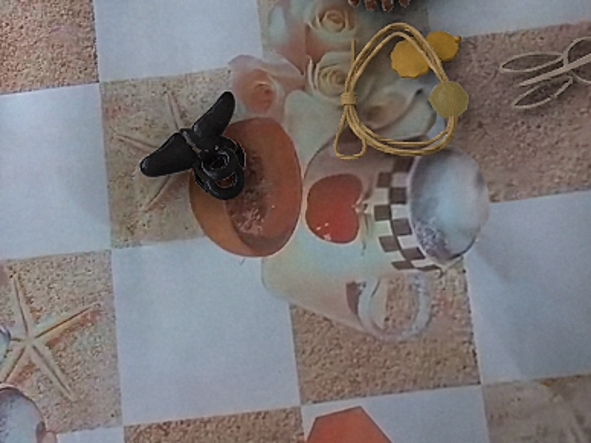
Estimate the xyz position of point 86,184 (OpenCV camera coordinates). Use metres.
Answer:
(-0.080, -0.014, 0.596)

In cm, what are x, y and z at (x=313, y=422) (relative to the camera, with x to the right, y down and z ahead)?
(0.7, 7.2, 56.4)

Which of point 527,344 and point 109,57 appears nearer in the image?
point 527,344

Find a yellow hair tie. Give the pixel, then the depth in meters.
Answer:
(431,54), 0.598 meters

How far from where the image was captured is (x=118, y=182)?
59.6cm

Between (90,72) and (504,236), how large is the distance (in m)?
0.17

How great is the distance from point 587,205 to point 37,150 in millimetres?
209

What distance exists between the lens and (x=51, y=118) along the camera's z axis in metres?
0.60

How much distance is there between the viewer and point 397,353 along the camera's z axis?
56.8cm

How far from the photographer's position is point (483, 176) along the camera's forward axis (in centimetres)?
58.9

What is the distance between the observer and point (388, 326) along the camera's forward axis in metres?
0.57

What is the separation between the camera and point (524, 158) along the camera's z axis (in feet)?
1.94

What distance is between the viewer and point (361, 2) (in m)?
0.61

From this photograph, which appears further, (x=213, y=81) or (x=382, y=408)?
(x=213, y=81)

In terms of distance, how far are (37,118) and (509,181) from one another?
182mm

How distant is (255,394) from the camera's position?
56.9cm

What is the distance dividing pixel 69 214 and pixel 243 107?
0.08 m
